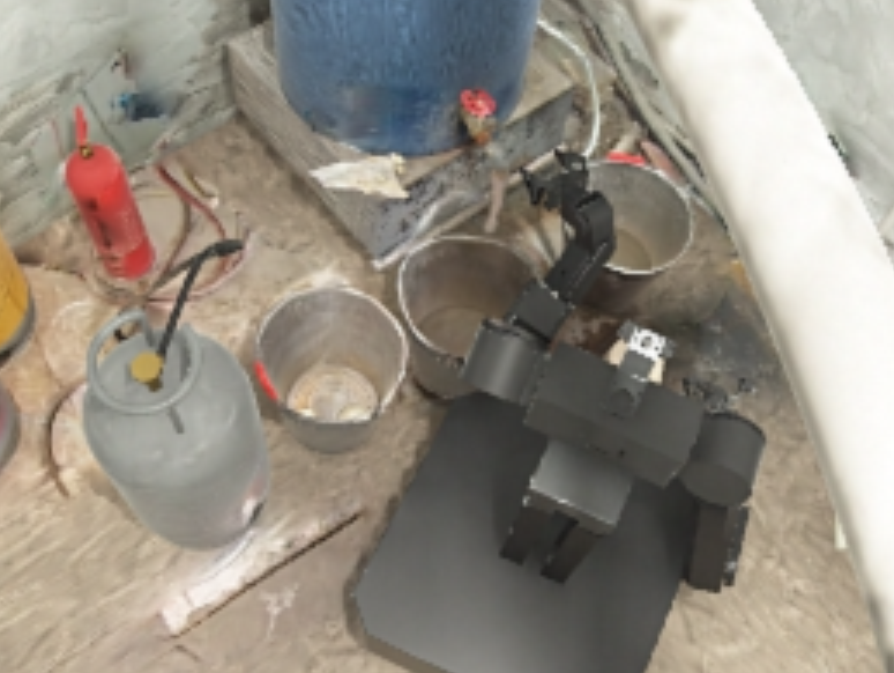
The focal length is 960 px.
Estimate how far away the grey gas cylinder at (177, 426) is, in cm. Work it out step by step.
Real size ≈ 32.8 cm
Edge pixels: (105, 475), (249, 379)
Size in the image = √((249 - 105)² + (475 - 379)²) = 173 px
Depth = focal length × real size / size in the image = 960 × 32.8 / 173 = 182.0 cm
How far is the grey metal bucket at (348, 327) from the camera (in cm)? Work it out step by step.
Real size ≈ 34.5 cm
Edge pixels: (291, 430), (360, 291)
Size in the image = √((360 - 291)² + (430 - 291)²) = 155 px
Depth = focal length × real size / size in the image = 960 × 34.5 / 155 = 213.7 cm
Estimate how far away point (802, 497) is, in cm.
218.2
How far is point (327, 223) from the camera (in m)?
2.601
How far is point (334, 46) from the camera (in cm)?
189.8
